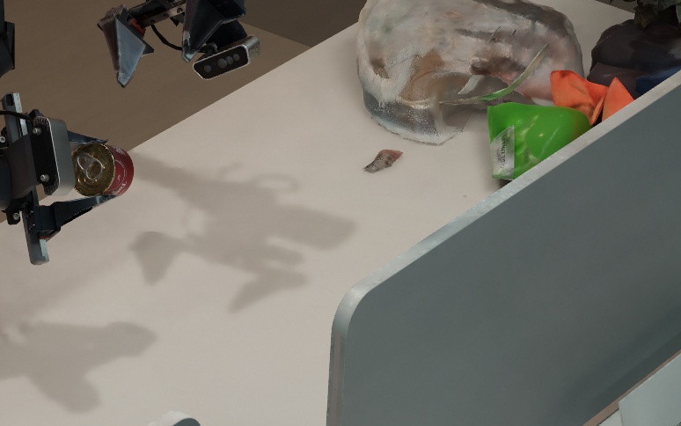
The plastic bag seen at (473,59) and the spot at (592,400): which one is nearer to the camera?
spot at (592,400)
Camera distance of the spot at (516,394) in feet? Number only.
10.2
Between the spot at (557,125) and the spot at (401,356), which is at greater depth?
spot at (557,125)
